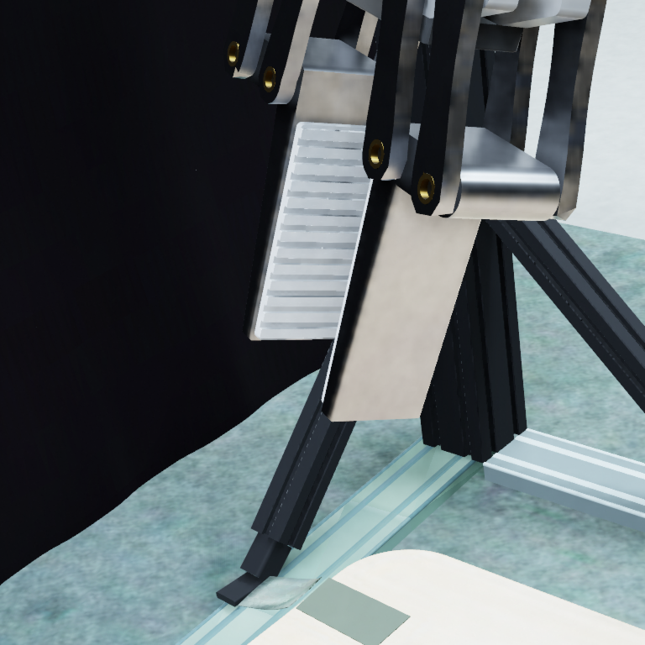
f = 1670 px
Is the surface at (91, 63) in excess of 12 ft from the lens?
=> nope
Is the surface at (136, 265) or is the surface at (262, 589) the farther one from the camera?
=> the surface at (136, 265)
What's the depth of the surface at (400, 285) in this frame?
=> 1.2 ft
how far the surface at (400, 285) from the surface at (262, 589)
=> 0.9 ft
Quick one: depth of the surface at (286, 417)?
=> 6.2 ft
What is the distance between the surface at (135, 579) and the surface at (615, 340), measured point to point?
=> 1.7 ft
